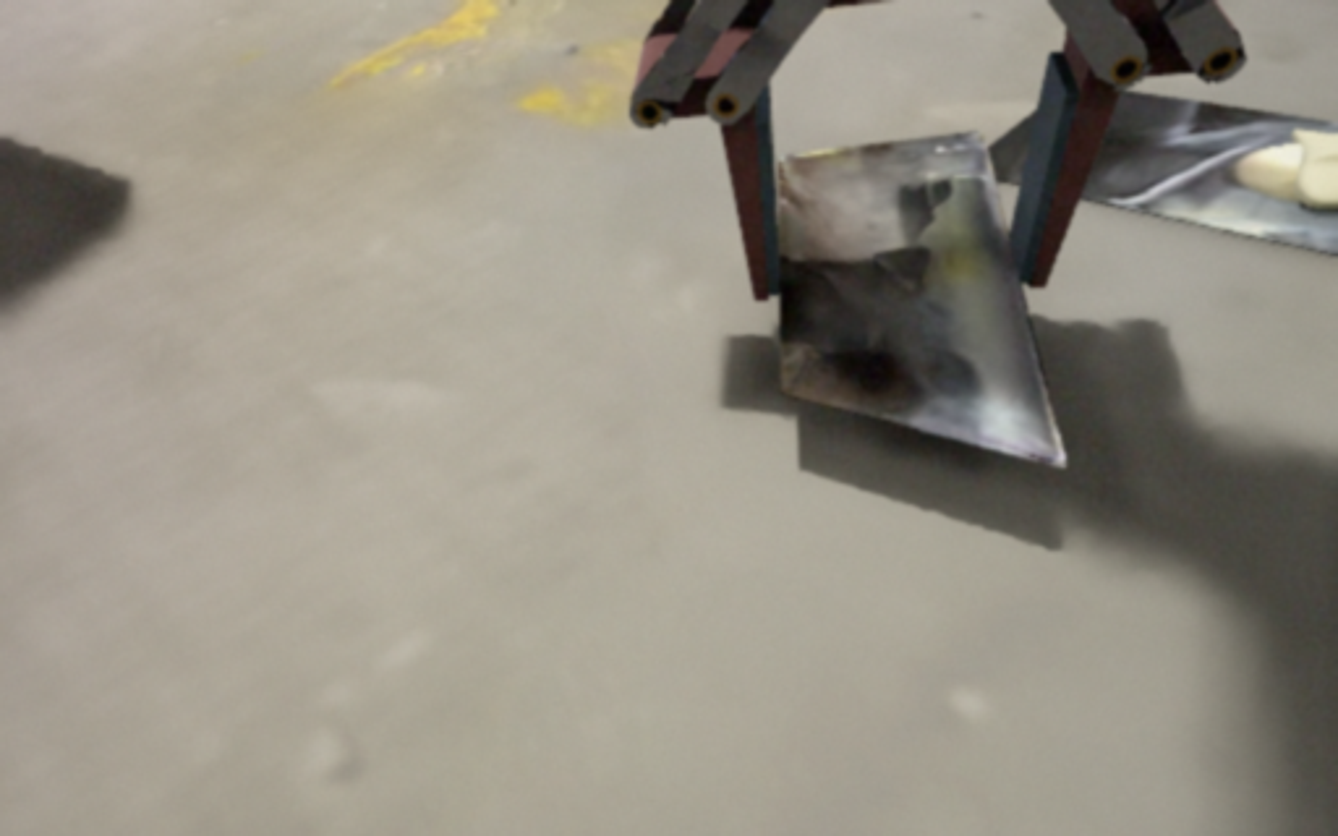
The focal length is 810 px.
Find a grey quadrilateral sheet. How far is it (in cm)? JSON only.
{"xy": [897, 197], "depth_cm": 26.1}
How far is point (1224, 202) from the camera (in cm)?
27.5
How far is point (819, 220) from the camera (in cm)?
26.0
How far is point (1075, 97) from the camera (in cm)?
18.5
